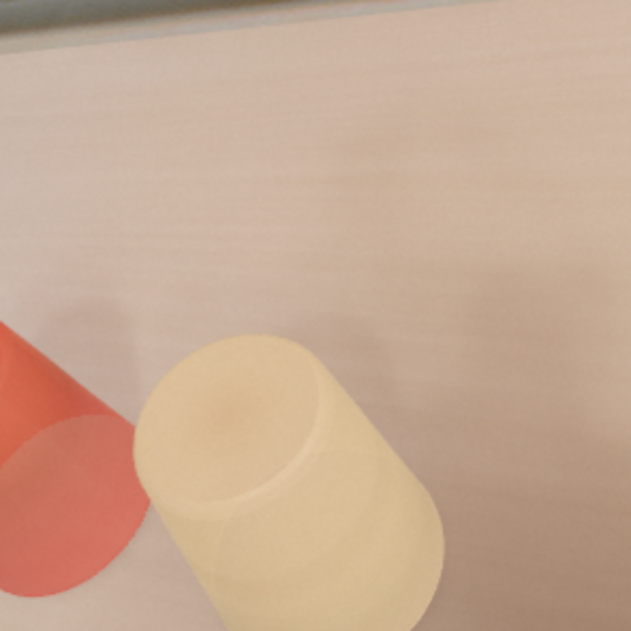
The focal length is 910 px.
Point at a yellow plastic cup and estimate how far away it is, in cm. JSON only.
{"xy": [300, 452], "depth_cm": 21.7}
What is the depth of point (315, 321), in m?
0.355
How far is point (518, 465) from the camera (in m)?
0.287
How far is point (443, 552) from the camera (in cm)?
27.9
